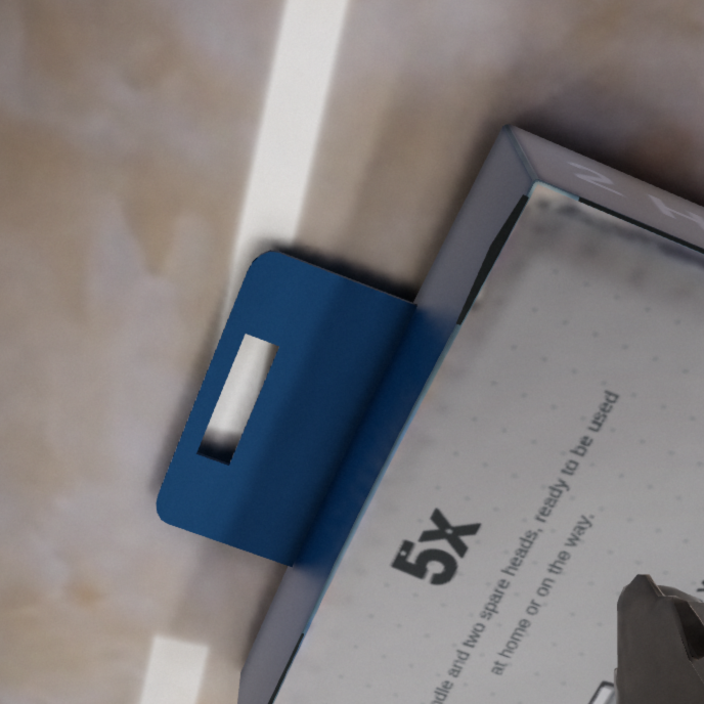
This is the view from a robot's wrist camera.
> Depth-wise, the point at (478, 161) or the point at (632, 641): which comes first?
The point at (632, 641)
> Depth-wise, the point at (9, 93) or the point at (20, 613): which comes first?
The point at (9, 93)
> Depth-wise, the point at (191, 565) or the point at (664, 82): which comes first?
The point at (664, 82)
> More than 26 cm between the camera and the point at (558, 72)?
No
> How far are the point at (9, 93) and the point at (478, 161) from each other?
Around 7 cm
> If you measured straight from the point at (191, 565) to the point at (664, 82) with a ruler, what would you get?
Around 12 cm
